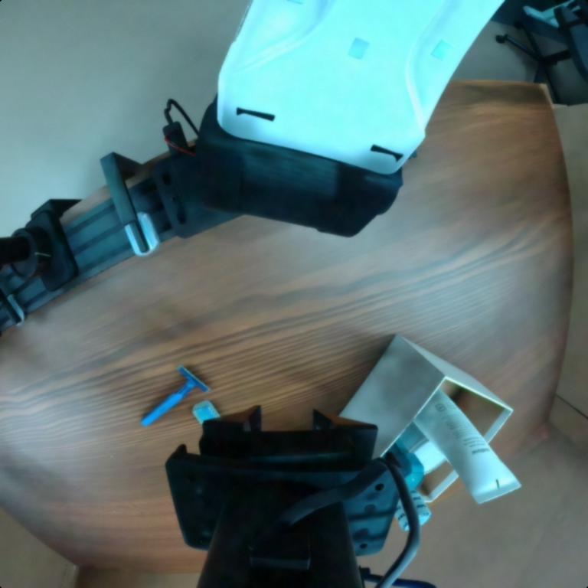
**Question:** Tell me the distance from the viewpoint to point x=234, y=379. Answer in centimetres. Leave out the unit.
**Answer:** 31.3

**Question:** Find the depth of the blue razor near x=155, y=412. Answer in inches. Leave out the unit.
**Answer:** 11.6

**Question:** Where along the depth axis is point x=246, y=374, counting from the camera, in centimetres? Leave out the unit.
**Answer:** 31.4

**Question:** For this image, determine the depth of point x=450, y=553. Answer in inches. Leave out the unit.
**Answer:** 14.6

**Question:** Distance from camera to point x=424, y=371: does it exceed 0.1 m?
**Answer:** Yes.

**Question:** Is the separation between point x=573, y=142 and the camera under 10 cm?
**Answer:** No.

